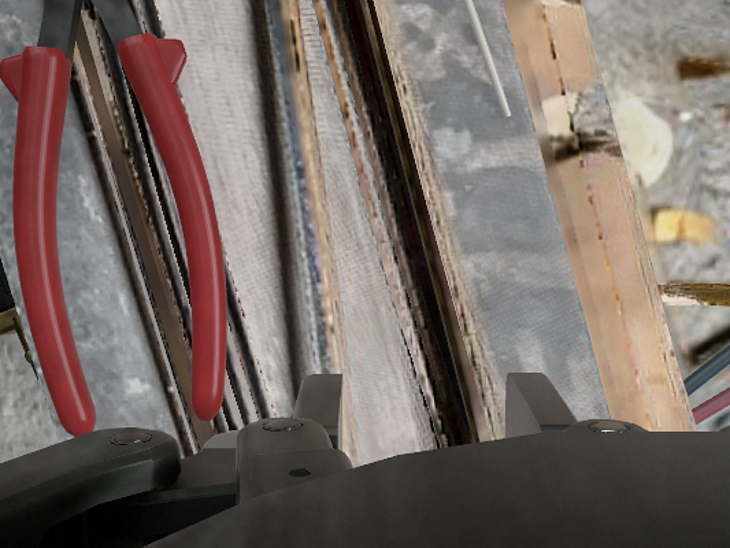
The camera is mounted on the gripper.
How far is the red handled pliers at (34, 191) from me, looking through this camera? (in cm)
About 28.4 cm.

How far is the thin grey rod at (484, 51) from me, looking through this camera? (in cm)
About 29.7 cm.

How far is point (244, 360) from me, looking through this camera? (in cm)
About 29.9 cm.

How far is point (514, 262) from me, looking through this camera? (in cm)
About 30.4 cm.

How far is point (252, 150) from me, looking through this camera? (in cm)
About 29.3 cm.

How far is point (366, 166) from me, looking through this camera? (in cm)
About 29.9 cm.

